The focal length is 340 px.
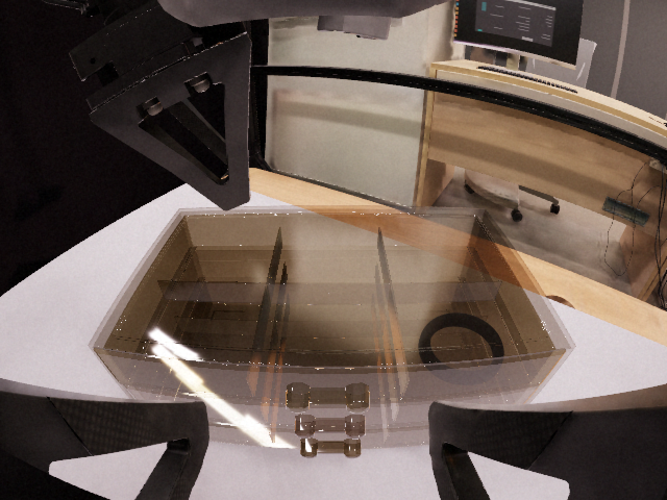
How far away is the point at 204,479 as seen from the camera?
6.57 inches

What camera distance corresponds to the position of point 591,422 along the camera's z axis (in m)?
0.03

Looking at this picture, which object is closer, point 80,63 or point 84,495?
point 84,495

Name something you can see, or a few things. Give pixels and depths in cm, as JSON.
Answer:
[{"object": "clear brown box", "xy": [288, 333], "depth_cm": 14.1}]

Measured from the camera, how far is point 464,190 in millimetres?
1880

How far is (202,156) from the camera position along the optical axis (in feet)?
5.50

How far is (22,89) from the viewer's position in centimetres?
73.6

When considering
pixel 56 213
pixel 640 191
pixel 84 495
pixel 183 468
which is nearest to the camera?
pixel 84 495

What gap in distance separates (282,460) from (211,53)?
0.22m

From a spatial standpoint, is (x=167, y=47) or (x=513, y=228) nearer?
(x=167, y=47)

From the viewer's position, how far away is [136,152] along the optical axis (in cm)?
131.4

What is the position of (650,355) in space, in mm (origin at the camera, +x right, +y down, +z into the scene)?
(320, 107, 219)

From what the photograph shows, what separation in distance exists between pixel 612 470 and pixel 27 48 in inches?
58.78

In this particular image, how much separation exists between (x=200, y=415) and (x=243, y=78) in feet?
0.38

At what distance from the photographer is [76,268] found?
0.33 meters

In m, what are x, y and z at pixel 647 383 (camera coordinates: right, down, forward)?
(0.290, 0.124, 0.196)

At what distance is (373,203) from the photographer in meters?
0.49

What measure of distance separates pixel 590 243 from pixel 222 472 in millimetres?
1951
